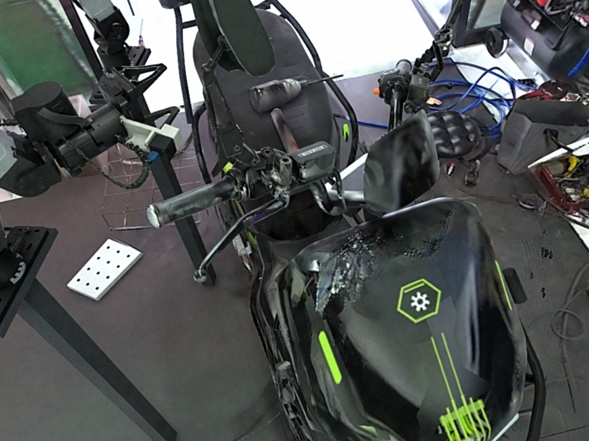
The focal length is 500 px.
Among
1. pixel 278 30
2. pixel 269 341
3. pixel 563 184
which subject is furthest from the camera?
pixel 563 184

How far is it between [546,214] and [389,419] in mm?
1479

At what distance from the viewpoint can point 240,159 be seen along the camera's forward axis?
60.0 cm

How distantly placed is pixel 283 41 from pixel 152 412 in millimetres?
1087

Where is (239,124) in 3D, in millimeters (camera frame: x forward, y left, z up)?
(1273, 140, 244)

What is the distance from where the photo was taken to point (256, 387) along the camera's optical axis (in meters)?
1.633

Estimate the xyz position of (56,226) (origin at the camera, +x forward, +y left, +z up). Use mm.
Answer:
(2178, 1033, -28)

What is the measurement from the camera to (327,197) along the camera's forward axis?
763mm

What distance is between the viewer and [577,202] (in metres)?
1.883

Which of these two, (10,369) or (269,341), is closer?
(269,341)

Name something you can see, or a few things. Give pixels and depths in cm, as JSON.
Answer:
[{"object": "black motorcycle", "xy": [391, 332], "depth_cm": 76.9}, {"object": "white perforated box", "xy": [110, 254], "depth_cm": 201.6}, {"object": "drill", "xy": [285, 93], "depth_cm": 123.8}, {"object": "black quilted stool", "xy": [451, 132], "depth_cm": 204.1}]

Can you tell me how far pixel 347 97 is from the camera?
8.326ft

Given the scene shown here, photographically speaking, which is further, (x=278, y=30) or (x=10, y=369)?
(x=10, y=369)

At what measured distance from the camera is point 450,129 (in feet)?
6.726

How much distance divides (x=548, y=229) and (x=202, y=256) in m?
1.294

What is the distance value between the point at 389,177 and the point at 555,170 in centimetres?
164.1

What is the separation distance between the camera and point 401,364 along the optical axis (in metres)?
0.769

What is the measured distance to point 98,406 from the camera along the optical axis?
1646mm
